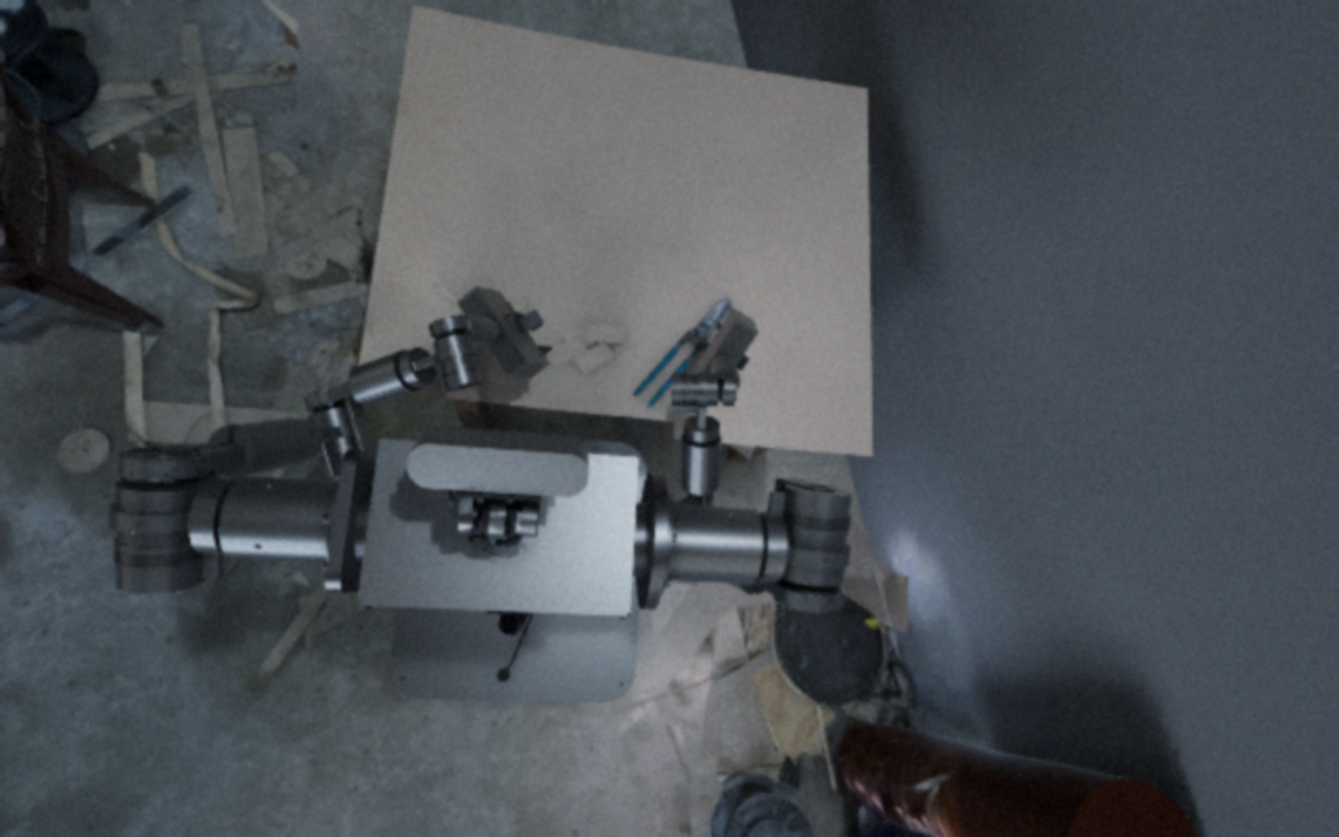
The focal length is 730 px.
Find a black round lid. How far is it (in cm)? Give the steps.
Pixel: (842, 655)
Opposite edges: (780, 666), (881, 636)
Size in pixels = sqrt((881 - 780)**2 + (666 - 636)**2) = 105 px
Real size ~ 32.0 cm
Distance = focal length * real size / size in pixels = 730 * 32.0 / 105 = 222.5 cm
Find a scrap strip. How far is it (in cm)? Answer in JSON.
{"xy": [118, 126], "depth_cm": 215.0}
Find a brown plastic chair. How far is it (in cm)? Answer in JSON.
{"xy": [42, 227], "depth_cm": 165.7}
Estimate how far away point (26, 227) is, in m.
1.598
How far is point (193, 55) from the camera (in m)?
2.231
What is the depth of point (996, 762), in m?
1.473
